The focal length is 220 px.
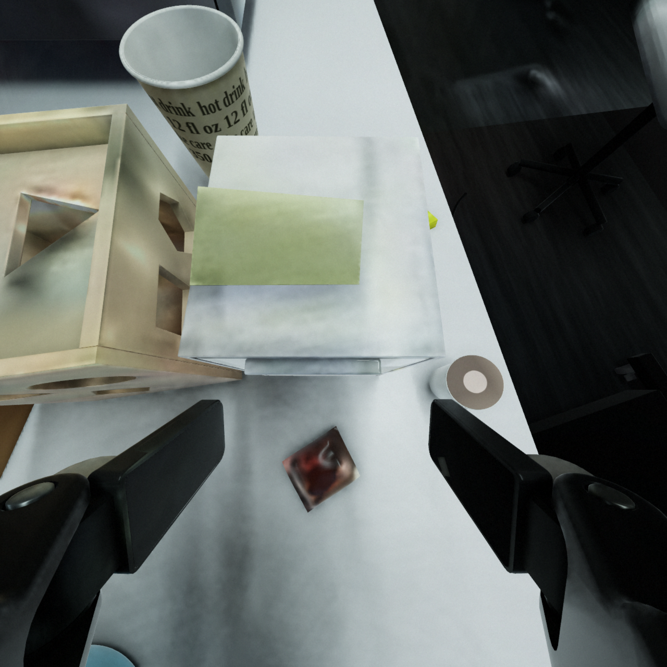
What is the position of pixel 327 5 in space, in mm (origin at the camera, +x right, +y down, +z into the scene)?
(-10, -555, 371)

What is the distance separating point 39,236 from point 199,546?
0.286 metres

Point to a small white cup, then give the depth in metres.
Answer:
[478,382], 0.174 metres

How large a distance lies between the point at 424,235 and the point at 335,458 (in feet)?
0.583

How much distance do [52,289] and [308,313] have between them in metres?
0.120

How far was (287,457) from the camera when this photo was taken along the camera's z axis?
20.1 centimetres

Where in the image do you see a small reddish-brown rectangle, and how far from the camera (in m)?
(327, 468), 0.182 m

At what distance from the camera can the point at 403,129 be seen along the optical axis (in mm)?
302

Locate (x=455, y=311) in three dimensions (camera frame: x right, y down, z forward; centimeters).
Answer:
(13.2, -2.3, 23.7)

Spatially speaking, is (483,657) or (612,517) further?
(483,657)

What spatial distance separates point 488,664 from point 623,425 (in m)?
1.027

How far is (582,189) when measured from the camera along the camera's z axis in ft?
3.626

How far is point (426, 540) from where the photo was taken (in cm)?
18.6

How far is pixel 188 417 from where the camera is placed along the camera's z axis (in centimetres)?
6.4

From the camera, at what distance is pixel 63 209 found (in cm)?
15.8

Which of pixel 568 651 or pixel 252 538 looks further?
pixel 252 538

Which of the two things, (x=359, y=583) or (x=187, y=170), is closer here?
(x=359, y=583)

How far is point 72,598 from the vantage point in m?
0.035

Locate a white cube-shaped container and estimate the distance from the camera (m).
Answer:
(266, 290), 0.099 m

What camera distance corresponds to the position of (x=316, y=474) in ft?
0.593
